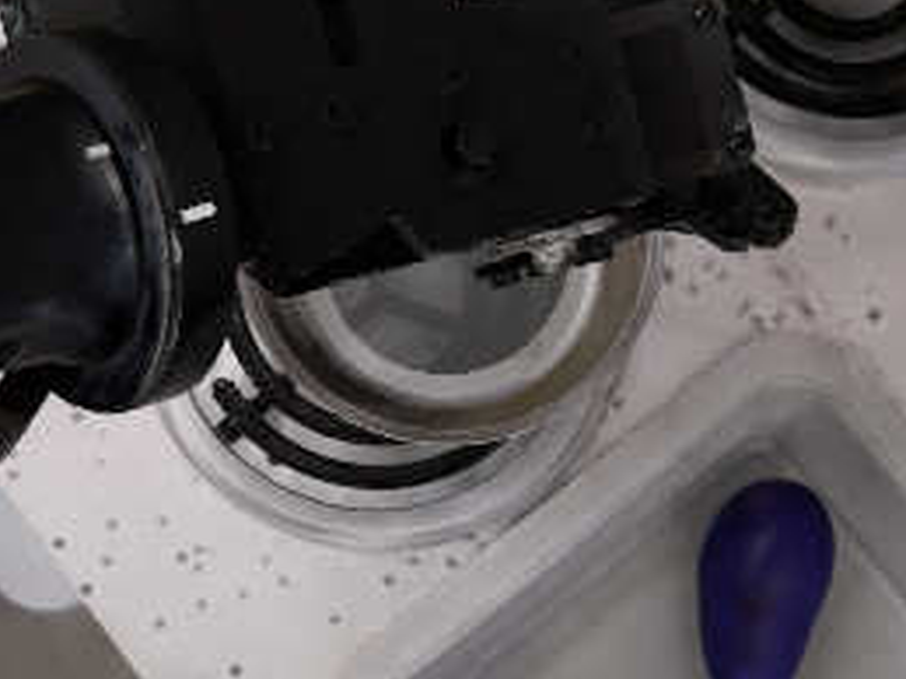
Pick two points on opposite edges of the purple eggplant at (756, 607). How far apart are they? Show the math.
Physical size ~ 3.6 cm
Edges: (696, 607), (822, 607)
Apparent size = 822 - 696 = 126 px
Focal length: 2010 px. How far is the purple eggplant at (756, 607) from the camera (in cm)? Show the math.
Depth = focal length * physical size / apparent size = 2010 * 3.6 / 126 = 57.4 cm
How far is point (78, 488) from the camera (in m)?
0.555
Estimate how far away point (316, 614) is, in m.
0.550
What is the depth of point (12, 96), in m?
0.238
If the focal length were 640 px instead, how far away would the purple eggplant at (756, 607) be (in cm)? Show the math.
Depth = focal length * physical size / apparent size = 640 * 3.6 / 126 = 18.3 cm
